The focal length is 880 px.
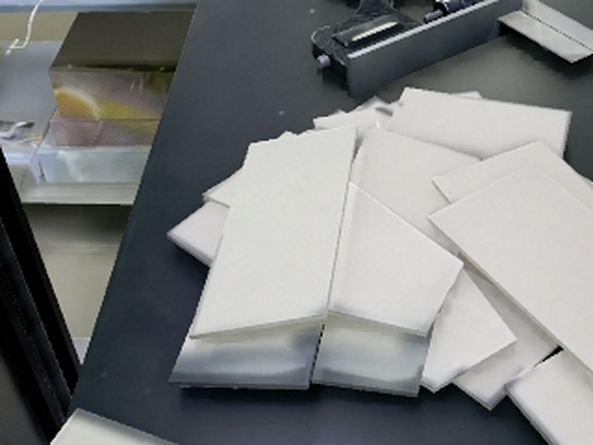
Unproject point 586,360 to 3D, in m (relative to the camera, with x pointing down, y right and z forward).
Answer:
(0.041, 0.086, 0.260)

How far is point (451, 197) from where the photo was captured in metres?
0.311

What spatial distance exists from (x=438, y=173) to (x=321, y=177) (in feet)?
0.143

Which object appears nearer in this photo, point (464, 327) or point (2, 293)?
point (464, 327)

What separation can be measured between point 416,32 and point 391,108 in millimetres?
44

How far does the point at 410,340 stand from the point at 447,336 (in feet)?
0.041

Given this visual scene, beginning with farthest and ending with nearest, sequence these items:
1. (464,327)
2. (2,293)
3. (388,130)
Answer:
1. (2,293)
2. (388,130)
3. (464,327)

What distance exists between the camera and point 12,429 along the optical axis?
2.668 ft

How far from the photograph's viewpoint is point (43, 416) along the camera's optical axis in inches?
31.88

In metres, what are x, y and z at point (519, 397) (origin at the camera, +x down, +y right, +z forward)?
(0.052, 0.066, 0.258)

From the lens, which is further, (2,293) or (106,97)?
(106,97)

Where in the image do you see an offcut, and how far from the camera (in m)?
[547,269], 0.285 m

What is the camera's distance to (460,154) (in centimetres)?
33.3

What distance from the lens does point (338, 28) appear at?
0.407 meters

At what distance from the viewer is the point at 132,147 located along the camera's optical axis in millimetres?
1401

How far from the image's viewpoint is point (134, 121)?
53.99 inches

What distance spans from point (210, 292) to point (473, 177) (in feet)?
0.342

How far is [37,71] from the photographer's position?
160.4 centimetres

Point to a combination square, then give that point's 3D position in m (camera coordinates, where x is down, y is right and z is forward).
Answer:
[345,49], at (-0.076, 0.022, 0.394)
